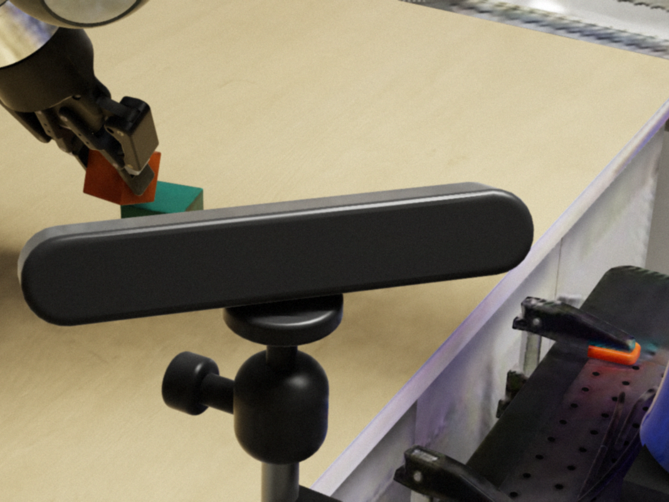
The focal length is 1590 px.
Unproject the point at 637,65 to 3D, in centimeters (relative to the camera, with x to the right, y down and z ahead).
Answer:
(31.4, -19.2, 164.3)

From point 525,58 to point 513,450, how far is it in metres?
0.57

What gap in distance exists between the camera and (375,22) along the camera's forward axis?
172.5 centimetres

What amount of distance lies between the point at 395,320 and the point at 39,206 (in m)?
0.34

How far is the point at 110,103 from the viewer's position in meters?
1.11

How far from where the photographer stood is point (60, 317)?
1.687ft

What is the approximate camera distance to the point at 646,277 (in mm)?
1439

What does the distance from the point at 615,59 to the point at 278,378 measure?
3.840ft

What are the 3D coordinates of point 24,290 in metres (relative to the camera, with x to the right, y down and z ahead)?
(-0.099, 0.013, 0.512)

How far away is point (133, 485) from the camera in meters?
1.01

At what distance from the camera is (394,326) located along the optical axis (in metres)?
1.19

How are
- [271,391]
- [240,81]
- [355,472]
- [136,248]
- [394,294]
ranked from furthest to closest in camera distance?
[240,81]
[394,294]
[355,472]
[271,391]
[136,248]

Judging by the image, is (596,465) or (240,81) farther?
(240,81)

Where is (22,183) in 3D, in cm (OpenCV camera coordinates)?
(-26.8, -5.8, 137.3)

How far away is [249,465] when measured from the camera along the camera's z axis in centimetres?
103.5

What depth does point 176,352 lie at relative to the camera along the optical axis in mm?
1149

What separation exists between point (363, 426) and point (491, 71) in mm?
633

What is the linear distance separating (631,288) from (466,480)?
1.269 ft

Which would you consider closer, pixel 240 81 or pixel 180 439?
pixel 180 439

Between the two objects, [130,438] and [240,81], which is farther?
[240,81]

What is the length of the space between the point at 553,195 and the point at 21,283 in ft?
3.01

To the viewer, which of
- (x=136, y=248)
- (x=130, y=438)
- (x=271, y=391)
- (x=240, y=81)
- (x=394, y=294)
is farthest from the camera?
(x=240, y=81)

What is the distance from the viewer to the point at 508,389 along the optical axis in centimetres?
135.3
